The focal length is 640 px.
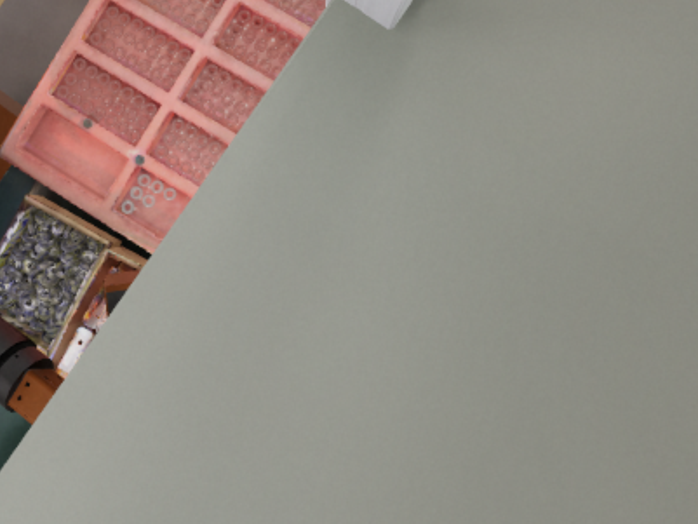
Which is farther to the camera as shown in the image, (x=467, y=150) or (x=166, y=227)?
(x=166, y=227)

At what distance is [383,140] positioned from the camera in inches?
13.91

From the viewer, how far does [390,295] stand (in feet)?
1.182

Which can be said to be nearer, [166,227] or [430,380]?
[430,380]

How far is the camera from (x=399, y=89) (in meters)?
0.352

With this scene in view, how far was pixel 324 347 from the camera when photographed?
360 mm

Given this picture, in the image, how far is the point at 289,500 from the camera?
1.198ft

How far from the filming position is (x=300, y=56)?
1.135 feet

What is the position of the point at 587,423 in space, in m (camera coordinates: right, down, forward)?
(0.122, 0.082, 0.373)

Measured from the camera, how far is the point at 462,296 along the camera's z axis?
1.192 feet

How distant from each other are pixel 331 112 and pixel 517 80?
10.2 cm

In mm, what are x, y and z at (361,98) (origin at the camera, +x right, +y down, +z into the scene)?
(6, -92, 350)

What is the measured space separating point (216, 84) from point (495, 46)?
50.5 centimetres

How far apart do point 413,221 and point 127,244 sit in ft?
1.832

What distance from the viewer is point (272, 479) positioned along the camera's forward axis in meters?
0.364

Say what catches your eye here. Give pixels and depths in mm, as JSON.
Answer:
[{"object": "washers", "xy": [117, 44], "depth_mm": 764}]

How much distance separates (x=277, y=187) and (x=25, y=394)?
0.303 meters
